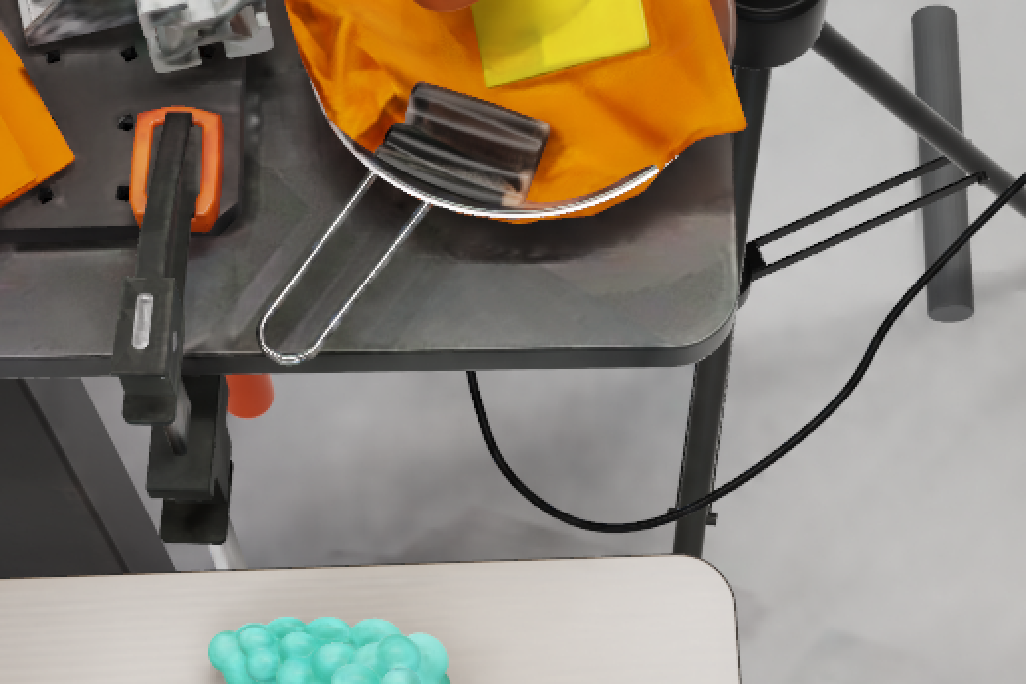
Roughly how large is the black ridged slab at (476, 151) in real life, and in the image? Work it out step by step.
True size ≈ 4.7 cm
Endpoints: (397, 123), (535, 172)
Apparent size = sqrt((535 - 397)^2 + (172 - 123)^2) = 146 px
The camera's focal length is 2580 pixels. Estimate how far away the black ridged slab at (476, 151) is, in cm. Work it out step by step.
Distance = focal length * true size / apparent size = 2580 * 4.7 / 146 = 83.1 cm
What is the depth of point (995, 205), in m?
1.321
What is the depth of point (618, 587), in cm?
78.1
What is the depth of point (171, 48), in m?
0.826
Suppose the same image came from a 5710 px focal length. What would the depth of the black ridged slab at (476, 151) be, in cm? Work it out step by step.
Distance = focal length * true size / apparent size = 5710 * 4.7 / 146 = 183.8 cm
